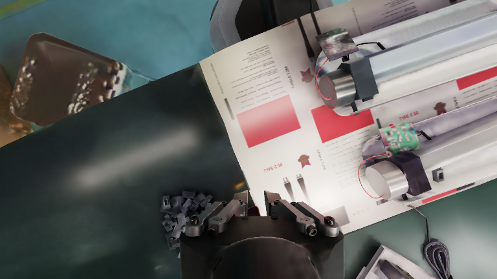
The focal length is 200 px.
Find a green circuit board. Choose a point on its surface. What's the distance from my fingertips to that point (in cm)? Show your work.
Where the fingertips would meet: at (255, 192), depth: about 22.9 cm
Green circuit board: at (397, 144), depth: about 27.9 cm
Ahead = object depth - fingertip depth = 27.9 - 22.9 = 5.0 cm
Right of the fingertips: about 20.0 cm
Down from the fingertips: about -5.5 cm
Total distance = sqrt(ahead^2 + right^2 + down^2) = sqrt(5.0^2 + 20.0^2 + (-5.5)^2) = 21.3 cm
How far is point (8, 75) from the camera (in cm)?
101.9
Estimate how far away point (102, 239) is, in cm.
32.3
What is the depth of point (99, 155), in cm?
31.3
